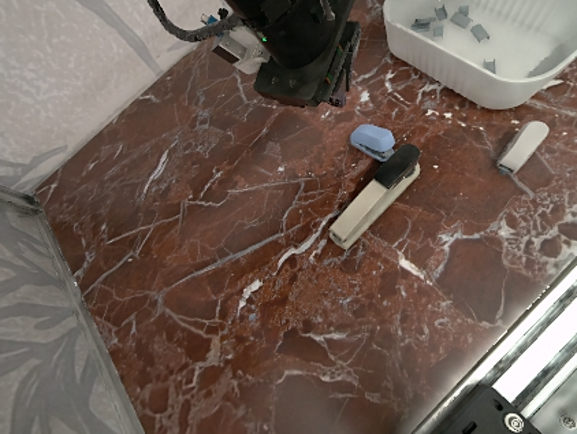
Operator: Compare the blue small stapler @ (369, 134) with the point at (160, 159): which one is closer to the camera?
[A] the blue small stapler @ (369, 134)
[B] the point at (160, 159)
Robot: A
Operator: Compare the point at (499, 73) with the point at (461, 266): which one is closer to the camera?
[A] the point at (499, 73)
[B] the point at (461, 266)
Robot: B
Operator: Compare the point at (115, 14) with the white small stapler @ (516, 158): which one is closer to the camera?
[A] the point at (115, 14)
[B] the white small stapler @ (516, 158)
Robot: B
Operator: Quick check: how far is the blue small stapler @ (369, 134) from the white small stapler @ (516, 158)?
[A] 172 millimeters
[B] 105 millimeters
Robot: A
